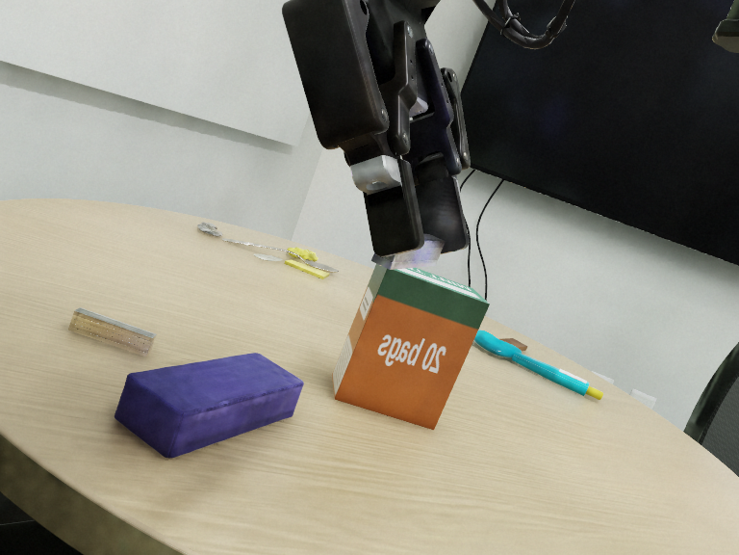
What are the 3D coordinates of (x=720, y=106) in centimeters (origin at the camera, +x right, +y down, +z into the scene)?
(101.3, -49.3, 176.1)

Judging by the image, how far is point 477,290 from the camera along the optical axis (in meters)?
2.072

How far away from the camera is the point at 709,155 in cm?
178.2

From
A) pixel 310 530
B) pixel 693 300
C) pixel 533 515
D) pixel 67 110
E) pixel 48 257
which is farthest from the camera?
pixel 693 300

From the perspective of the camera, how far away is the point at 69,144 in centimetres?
102.1

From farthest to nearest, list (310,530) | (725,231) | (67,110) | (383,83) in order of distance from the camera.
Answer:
(725,231) → (67,110) → (310,530) → (383,83)

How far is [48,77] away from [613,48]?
1.550 meters

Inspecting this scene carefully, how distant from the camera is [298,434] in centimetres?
42.4

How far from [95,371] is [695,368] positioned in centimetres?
196.1

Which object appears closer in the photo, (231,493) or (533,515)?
(231,493)

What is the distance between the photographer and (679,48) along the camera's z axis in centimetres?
177.1

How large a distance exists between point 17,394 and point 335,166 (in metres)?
1.865

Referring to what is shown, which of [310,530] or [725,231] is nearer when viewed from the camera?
[310,530]

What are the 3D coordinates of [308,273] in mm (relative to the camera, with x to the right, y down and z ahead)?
(-92, -7, 921)

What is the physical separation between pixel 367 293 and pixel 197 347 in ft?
0.485

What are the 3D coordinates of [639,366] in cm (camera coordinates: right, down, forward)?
(87.2, 28.7, 196.9)

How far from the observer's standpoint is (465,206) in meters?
2.054

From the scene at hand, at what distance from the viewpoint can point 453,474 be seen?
45.4 cm

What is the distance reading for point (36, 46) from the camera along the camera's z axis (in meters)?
0.850

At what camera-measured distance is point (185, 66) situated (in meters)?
1.184

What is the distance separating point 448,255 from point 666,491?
1.520 metres

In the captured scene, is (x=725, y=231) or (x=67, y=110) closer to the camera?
(x=67, y=110)

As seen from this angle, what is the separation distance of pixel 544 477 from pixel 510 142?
155.2 centimetres
